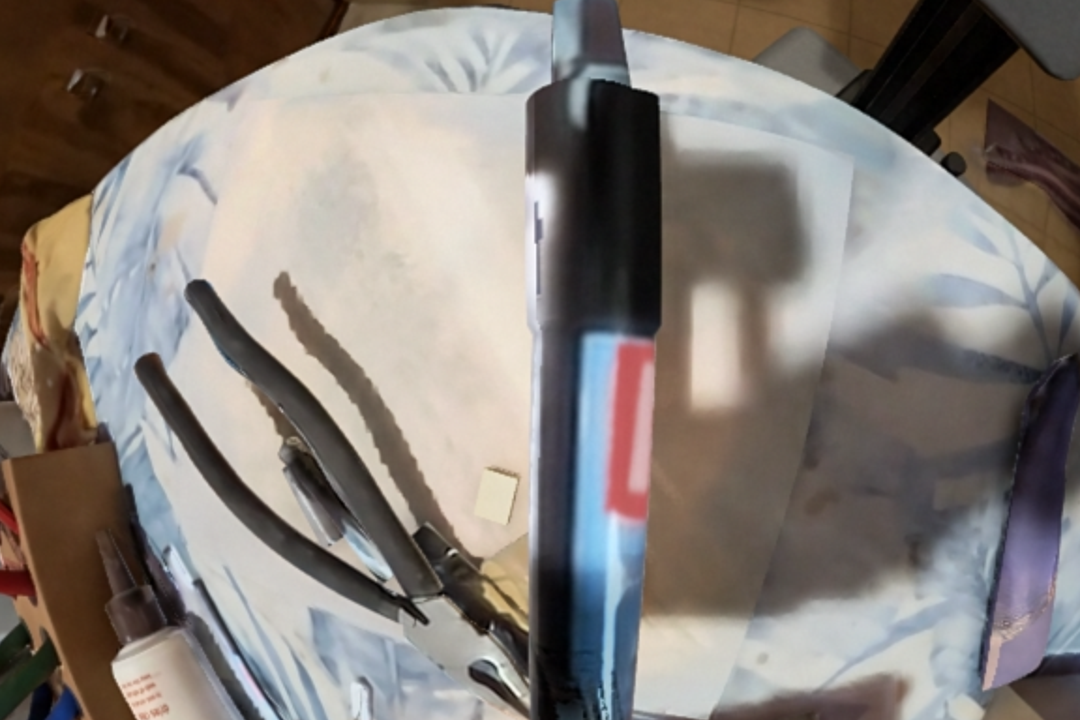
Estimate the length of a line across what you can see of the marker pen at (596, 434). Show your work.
Physical size ≈ 1.9 cm
Endpoints: (529, 434), (652, 434)
Apparent size = 652 - 529 = 123 px
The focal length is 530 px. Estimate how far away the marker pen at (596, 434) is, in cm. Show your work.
Distance = focal length * physical size / apparent size = 530 * 1.9 / 123 = 8.2 cm
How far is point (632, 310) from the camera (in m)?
0.079
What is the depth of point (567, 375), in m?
0.078
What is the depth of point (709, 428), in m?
0.178
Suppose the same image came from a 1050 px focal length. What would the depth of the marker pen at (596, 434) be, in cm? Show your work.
Distance = focal length * physical size / apparent size = 1050 * 1.9 / 123 = 16.2 cm
